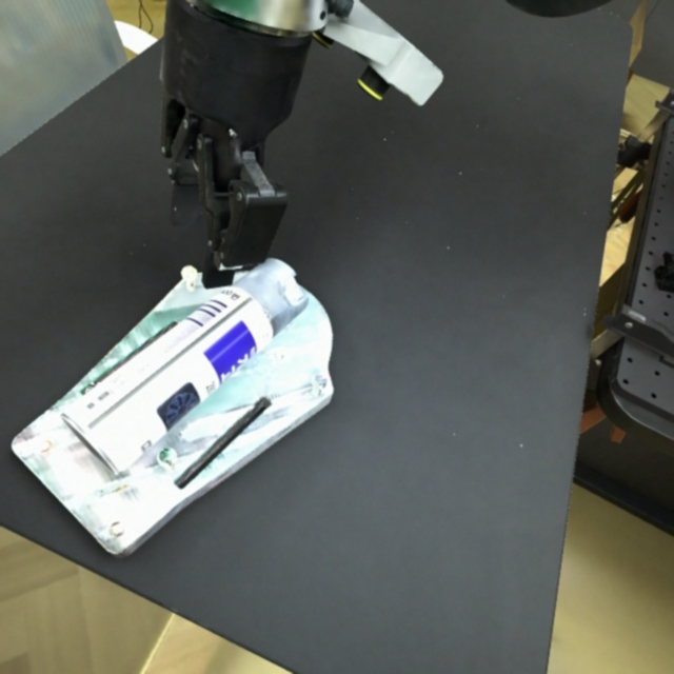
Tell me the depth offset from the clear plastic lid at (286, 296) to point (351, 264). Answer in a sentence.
Point (351, 264) is 128 mm farther back.
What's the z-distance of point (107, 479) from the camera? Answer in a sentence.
It's roughly 380 mm from the lens.
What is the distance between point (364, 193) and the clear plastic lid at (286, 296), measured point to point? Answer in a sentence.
My estimate is 255 mm.
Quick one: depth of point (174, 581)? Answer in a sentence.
Point (174, 581) sits about 369 mm away.
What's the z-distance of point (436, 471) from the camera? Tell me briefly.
448 mm from the camera.
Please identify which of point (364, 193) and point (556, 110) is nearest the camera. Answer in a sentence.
That's point (364, 193).
